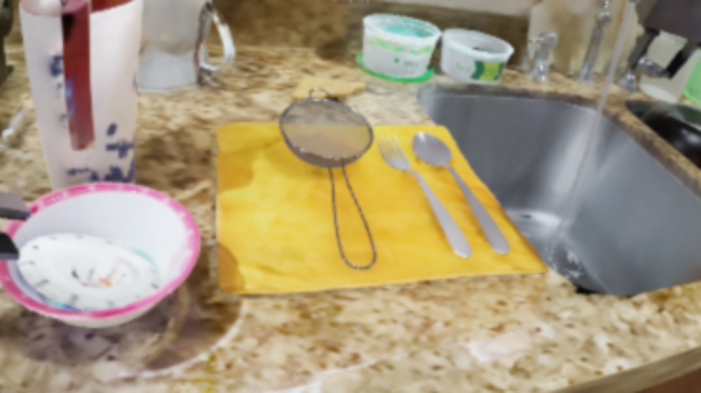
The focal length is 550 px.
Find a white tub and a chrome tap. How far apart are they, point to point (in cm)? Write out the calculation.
White tub: at (488, 67), depth: about 80.8 cm
Chrome tap: at (594, 46), depth: about 89.6 cm
Offset across the image: about 21.9 cm
Depth offset = 89.6 - 80.8 = 8.8 cm
Straight-line distance = sqrt(offset across the image^2 + depth offset^2) = sqrt(21.9^2 + 8.8^2) = 23.6 cm
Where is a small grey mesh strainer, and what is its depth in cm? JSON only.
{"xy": [310, 128], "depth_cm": 56.8}
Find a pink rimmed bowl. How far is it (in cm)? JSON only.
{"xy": [180, 245], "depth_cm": 36.3}
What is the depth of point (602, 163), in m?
0.874
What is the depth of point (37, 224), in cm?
34.6
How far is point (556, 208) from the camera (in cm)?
97.1
